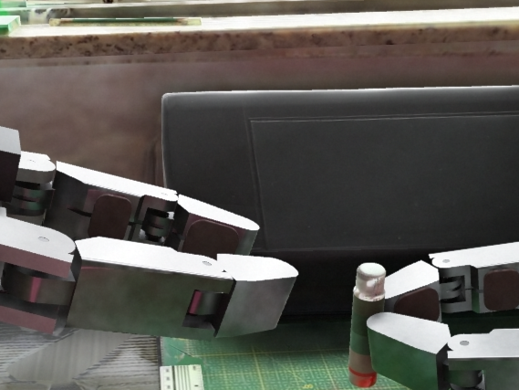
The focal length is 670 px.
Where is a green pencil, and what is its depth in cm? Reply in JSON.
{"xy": [98, 21], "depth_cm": 61.6}
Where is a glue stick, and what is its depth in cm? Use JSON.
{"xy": [364, 302], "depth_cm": 41.9}
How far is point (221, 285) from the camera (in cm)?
31.9
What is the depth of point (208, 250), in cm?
40.4
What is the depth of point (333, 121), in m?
0.560
